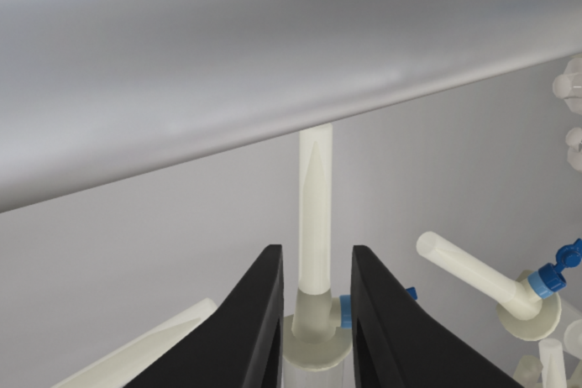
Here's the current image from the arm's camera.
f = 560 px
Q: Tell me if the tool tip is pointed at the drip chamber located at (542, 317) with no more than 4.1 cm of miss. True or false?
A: false
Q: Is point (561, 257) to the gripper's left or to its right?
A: right
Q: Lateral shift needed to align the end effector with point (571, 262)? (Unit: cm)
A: 6.7 cm right
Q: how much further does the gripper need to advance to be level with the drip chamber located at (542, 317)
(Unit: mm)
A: about 20 mm
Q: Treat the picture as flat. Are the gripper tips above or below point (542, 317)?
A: above
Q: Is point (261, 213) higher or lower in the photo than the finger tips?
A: higher
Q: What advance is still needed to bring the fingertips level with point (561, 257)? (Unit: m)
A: about 0.025 m
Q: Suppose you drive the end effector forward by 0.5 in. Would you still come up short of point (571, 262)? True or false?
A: true
